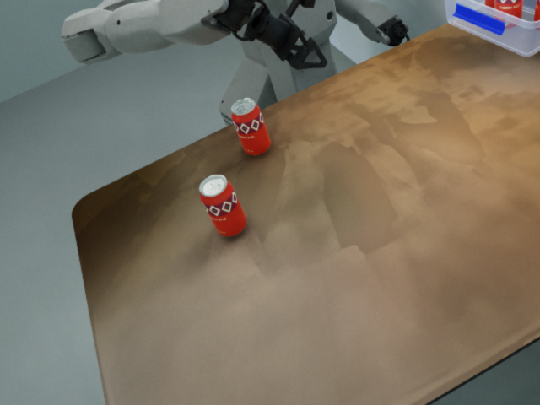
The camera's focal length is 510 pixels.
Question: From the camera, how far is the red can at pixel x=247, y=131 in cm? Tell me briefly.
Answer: Estimated at 111 centimeters.

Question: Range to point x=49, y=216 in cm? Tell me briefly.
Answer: Close to 243 centimeters.

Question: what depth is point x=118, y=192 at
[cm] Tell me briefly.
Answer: 121 centimeters from the camera.

